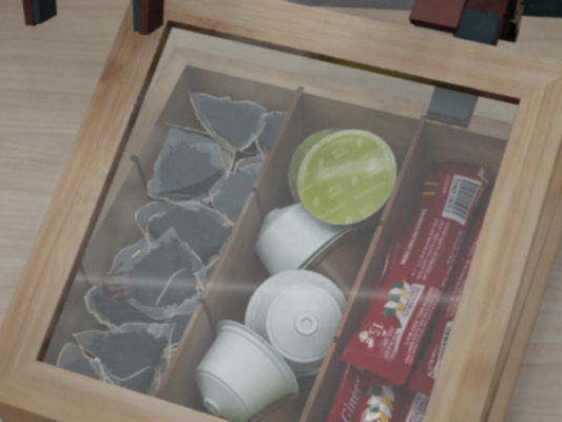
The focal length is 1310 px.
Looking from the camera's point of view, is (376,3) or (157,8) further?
(376,3)

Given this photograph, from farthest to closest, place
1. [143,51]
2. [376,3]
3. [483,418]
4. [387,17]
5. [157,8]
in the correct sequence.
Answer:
1. [376,3]
2. [387,17]
3. [143,51]
4. [157,8]
5. [483,418]

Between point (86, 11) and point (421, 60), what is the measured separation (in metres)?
0.311

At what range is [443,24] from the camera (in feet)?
1.801

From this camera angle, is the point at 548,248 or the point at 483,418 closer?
the point at 483,418

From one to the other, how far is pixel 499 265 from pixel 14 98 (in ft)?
1.218

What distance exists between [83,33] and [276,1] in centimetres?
23.5

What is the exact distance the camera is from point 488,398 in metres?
0.576

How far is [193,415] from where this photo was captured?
1.941 ft

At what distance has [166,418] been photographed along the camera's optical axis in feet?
1.948

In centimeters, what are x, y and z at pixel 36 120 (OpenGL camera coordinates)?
(-15.2, 5.6, -81.5)

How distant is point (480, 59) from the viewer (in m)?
0.621

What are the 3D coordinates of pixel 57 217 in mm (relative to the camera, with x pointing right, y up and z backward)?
(-109, -3, -638)

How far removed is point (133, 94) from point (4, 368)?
148mm

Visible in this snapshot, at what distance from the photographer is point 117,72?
65.8 cm

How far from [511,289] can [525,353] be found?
117 mm

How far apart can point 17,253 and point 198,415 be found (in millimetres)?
217

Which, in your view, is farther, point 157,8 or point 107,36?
point 107,36

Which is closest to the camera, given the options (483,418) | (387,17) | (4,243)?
(483,418)

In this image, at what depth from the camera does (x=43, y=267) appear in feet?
2.070

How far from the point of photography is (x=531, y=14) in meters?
1.692

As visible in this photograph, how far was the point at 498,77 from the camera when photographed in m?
0.616

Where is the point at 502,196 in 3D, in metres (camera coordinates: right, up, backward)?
(0.101, 0.006, -0.596)
